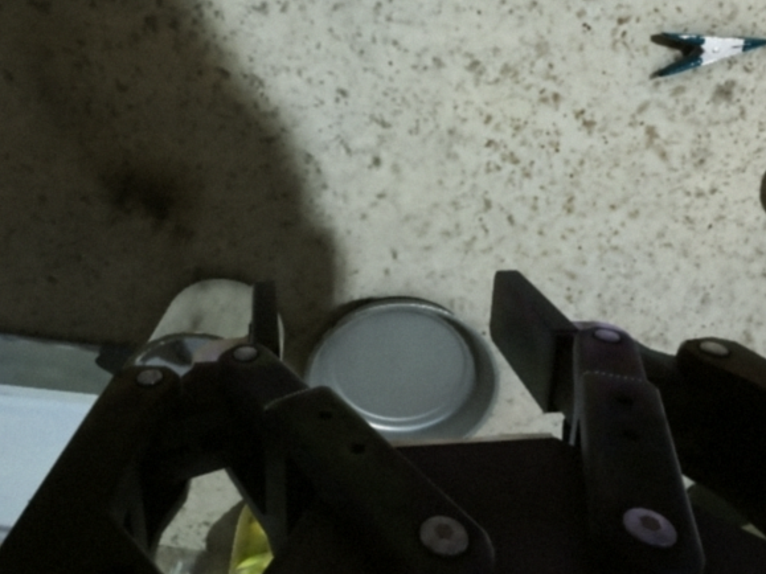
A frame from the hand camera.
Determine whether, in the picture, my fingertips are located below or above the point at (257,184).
below
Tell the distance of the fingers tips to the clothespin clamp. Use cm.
28.1 cm
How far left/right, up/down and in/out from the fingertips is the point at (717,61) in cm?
right 22.8 cm, up 5.5 cm, forward 18.3 cm
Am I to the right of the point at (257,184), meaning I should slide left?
yes
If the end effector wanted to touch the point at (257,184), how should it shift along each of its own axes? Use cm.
left 3.8 cm, down 2.5 cm, forward 22.6 cm
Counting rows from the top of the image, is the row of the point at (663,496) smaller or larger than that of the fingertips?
larger
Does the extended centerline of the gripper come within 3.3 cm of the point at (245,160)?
no
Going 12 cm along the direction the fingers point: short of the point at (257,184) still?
yes
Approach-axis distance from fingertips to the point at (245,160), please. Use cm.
22.5 cm
